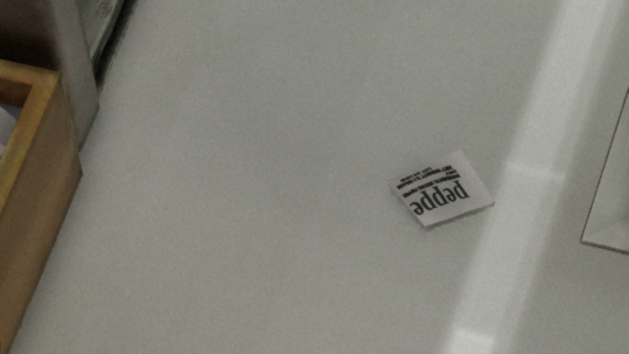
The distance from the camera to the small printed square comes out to 87 cm.
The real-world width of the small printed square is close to 3 cm.
